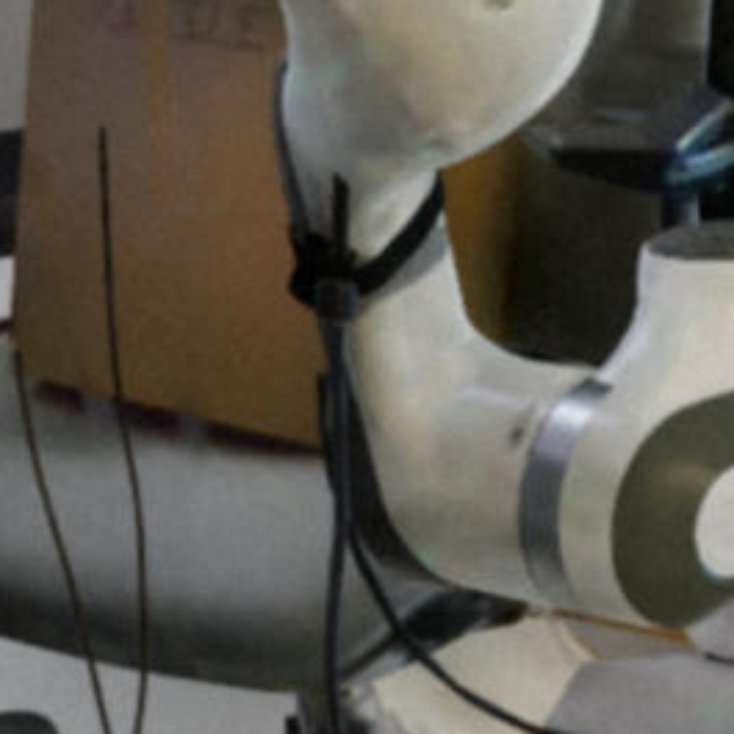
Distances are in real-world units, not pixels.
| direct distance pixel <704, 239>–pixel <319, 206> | 16.6 centimeters |
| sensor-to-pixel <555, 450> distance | 110.3 centimeters |
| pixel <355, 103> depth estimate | 100.7 centimeters |
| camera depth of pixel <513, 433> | 111.9 centimeters |
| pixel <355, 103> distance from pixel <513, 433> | 17.3 centimeters |
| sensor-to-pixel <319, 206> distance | 108.6 centimeters |
